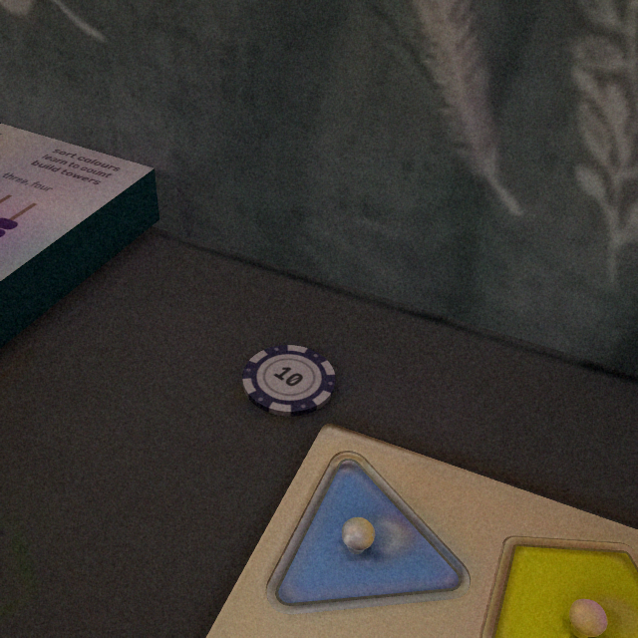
Depth reading at the spot at pixel <243, 596>? No need to be exact.
Around 22 centimetres.

camera to the spot at pixel <362, 498> distance pls
No need to be exact.
I'd say 25 centimetres.

Is the spot at pixel <45, 158> or is the spot at pixel <480, 576> the farther one from the camera?
Farther: the spot at pixel <45, 158>

Depth of the spot at pixel <390, 605> from the viewer? No need to be exact.
Somewhere near 22 centimetres.

What depth does the camera see the spot at pixel <473, 553> at? No need to be exact.
Its depth is about 23 centimetres.

Determine whether the spot at pixel <485, 636> is located at a distance greater than 30 centimetres from the camera. True or false?
False

Determine the distance from the spot at pixel <485, 636> to the spot at pixel <473, 553>. No need to be exact.
approx 3 centimetres

